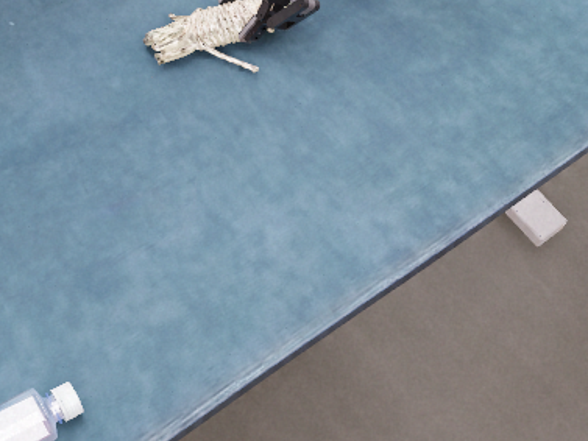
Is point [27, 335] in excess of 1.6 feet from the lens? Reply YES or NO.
YES
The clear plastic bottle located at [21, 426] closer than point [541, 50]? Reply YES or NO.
YES
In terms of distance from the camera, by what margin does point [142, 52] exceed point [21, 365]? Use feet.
0.6
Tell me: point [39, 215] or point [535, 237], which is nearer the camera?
point [39, 215]
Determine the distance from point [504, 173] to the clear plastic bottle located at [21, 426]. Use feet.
1.9
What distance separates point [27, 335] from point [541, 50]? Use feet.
2.2
